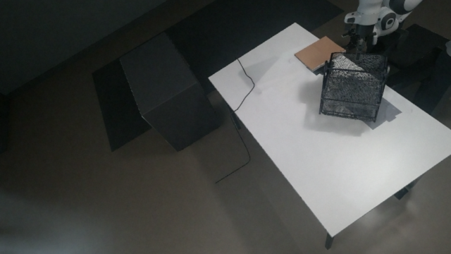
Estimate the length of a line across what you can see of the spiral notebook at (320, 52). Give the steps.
True span: about 25.6 cm
Opposite edges: (302, 63), (336, 44)
Span in the image = sqrt((336 - 302)^2 + (63 - 44)^2) = 39 px
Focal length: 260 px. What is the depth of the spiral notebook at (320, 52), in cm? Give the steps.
Distance from the camera = focal length * true span / span in the image = 260 * 25.6 / 39 = 170.7 cm
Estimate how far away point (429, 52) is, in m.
1.692
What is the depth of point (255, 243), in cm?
193.2
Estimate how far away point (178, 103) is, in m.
2.072
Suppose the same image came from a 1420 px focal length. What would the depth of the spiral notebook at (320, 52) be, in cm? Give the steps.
Distance from the camera = focal length * true span / span in the image = 1420 * 25.6 / 39 = 932.1 cm
